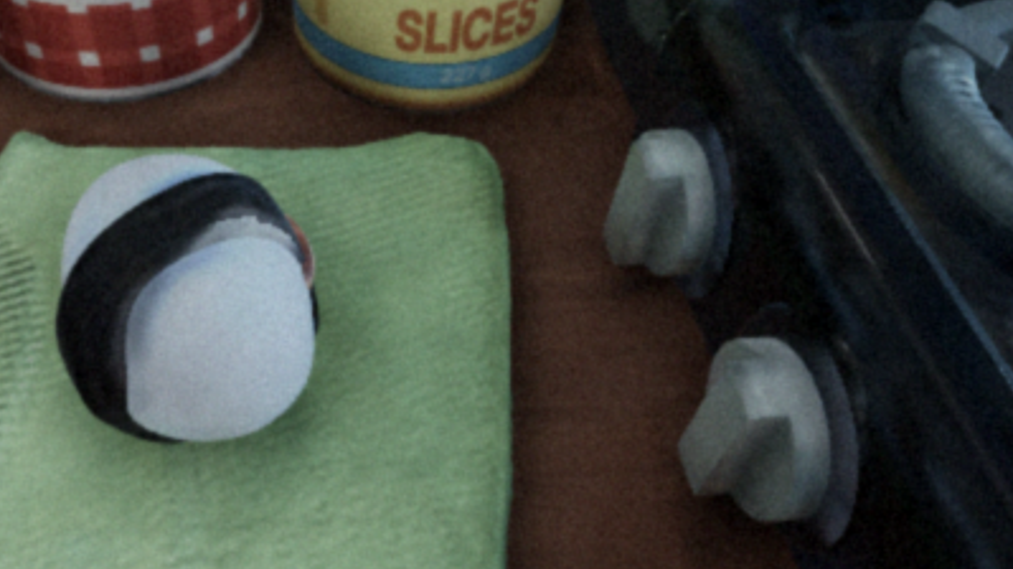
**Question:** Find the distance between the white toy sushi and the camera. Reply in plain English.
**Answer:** The white toy sushi lies at roughly 13 cm from the camera.

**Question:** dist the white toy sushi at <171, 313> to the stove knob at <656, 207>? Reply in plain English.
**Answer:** The direct distance between the white toy sushi at <171, 313> and the stove knob at <656, 207> works out to 9 cm.

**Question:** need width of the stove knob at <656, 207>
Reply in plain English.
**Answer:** The real width of the stove knob at <656, 207> is roughly 2 cm.

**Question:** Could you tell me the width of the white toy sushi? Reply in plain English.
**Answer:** From the image, the width of the white toy sushi is estimated at 4 cm.

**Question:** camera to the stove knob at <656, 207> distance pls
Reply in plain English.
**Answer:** Measured from the camera, the stove knob at <656, 207> is 17 cm away.

